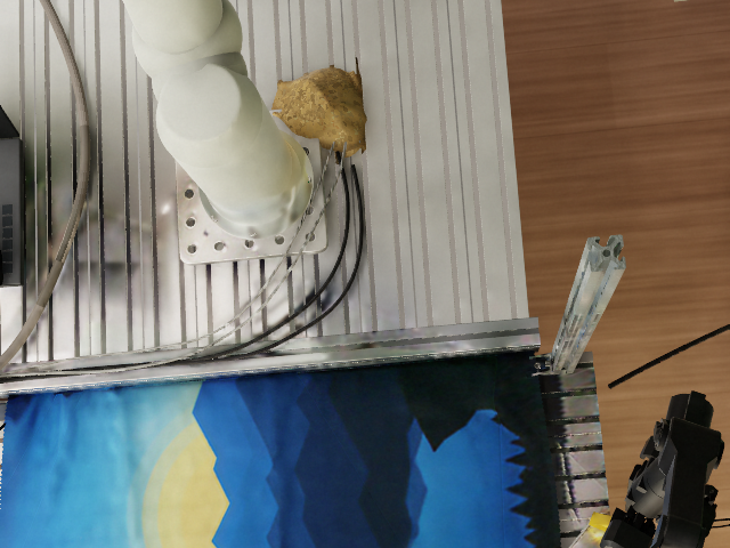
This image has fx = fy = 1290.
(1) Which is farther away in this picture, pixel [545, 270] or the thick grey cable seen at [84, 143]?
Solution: I'd go with pixel [545, 270].
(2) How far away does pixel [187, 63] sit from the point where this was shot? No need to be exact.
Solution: 153 centimeters or so.
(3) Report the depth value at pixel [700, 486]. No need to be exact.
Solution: That's 147 centimeters.
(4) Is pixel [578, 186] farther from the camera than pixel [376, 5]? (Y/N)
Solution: Y
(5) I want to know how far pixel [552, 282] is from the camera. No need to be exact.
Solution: Somewhere near 265 centimeters.
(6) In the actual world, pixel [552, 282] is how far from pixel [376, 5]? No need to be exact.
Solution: roughly 91 centimeters
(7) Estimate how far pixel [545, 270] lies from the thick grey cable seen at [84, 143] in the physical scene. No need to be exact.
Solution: approx 110 centimeters
